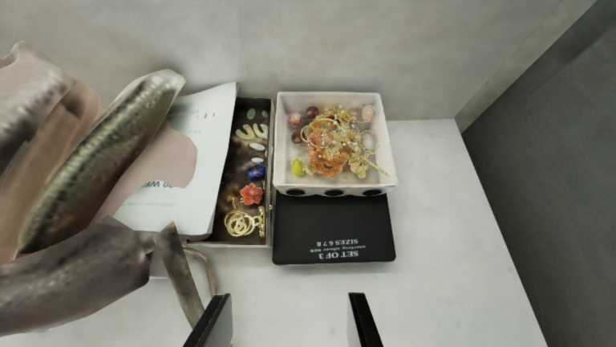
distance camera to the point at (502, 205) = 10.6in.
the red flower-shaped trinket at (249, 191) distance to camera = 8.0in.
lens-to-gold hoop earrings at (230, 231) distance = 7.8in.
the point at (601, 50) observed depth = 6.9in.
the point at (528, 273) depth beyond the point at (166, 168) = 2.0in.
